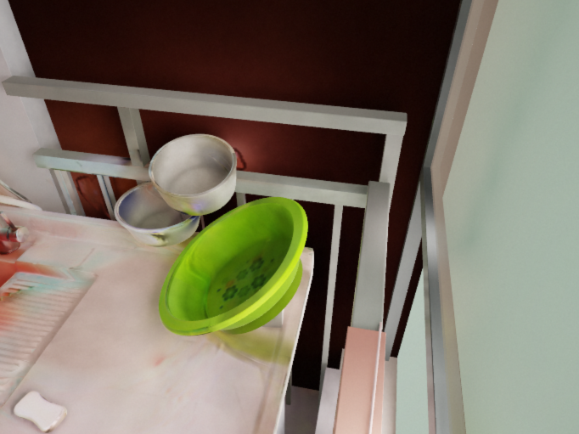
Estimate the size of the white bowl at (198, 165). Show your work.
True span ≈ 19.5 cm
Edge pixels: (149, 174), (236, 174)
Apparent span = 236 - 149 = 87 px
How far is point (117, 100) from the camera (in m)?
1.03
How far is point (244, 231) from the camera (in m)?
1.06
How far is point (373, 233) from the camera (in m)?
0.89
